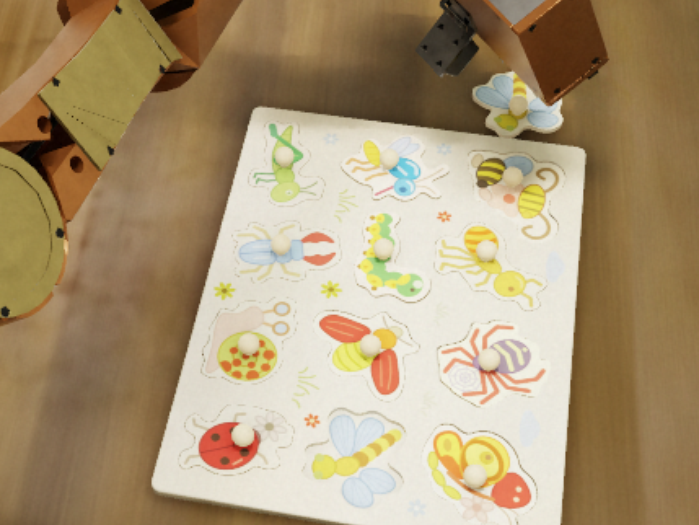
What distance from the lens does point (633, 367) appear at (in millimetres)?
776

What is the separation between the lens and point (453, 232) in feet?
2.701

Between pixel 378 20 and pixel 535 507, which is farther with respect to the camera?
pixel 378 20

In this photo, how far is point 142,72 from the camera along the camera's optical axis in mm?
461

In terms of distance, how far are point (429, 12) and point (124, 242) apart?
0.975ft

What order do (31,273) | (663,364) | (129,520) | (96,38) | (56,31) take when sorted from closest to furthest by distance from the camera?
(31,273)
(96,38)
(129,520)
(663,364)
(56,31)

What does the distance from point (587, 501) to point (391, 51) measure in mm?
364

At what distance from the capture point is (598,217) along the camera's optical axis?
2.769 feet

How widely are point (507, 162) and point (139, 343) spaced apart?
27.1 cm

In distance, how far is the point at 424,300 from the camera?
790 millimetres

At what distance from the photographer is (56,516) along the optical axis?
70.1cm

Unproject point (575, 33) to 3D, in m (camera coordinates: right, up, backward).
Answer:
(0.122, 0.124, -0.716)

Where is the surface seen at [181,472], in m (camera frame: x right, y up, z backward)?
(-0.093, -0.116, -0.713)

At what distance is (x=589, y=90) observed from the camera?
0.913 m

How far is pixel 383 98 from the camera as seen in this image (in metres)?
0.902

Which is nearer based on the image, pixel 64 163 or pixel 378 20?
pixel 64 163

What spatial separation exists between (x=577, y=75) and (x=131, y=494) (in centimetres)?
34.5
